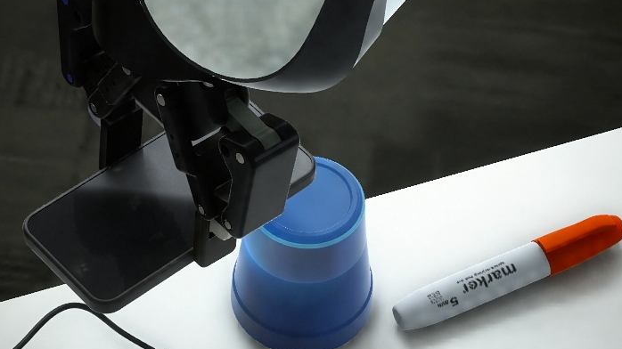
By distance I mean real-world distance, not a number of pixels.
(1) dist the spot at x=412, y=51 to the spot at x=298, y=187? A rough figure will do. Tell me briefly.
Solution: Just about 105 cm.
(2) Work out how far the black usb cable at x=44, y=320 is from the camera's viewpoint. A rough figure will do. Tell me briefly.
Solution: Around 105 cm.
(3) Checking: how far is the spot at x=581, y=289 from my camera right now? A rough figure will do. Tell me briefly.
Solution: Roughly 116 cm.
(4) Find the depth of the spot at x=257, y=120. A rough figure will do. Answer in a sentence.
Solution: It's 95 cm away.
(5) How far are the spot at x=613, y=28 and the black usb cable at x=44, y=320 from each other? A rough figure will do. Answer in a sentence.
Solution: It comes to 117 cm.
(6) What's the depth to the spot at x=298, y=187? A rough figure will do. Answer in a sentence.
Solution: I'd say 105 cm.
